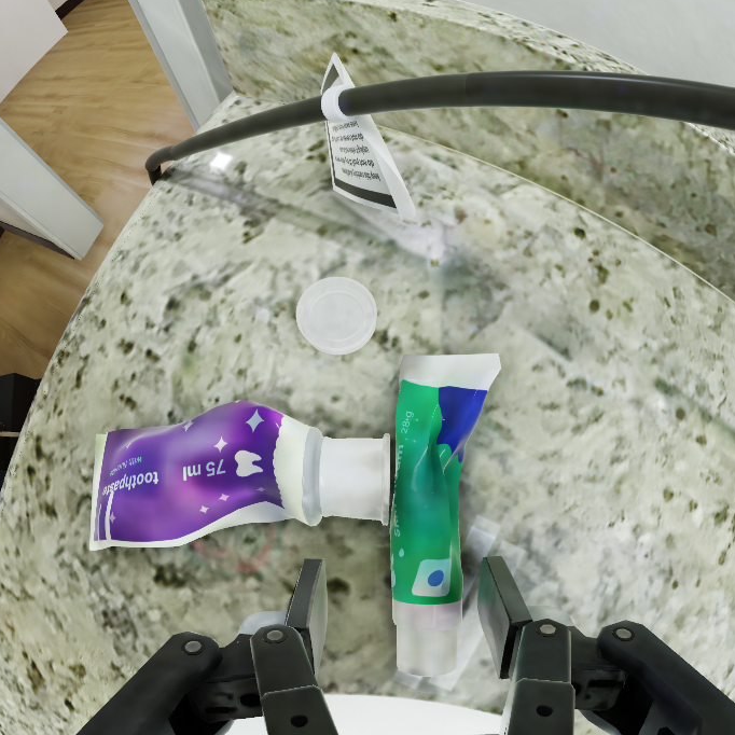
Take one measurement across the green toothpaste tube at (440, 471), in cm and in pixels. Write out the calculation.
Physical span ≈ 9.7 cm
Edges: (427, 631), (451, 354)
Span in pixels = sqrt((451 - 427)^2 + (631 - 354)^2) = 278 px
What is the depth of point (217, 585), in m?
0.162
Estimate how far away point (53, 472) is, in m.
0.170
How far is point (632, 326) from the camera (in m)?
0.173
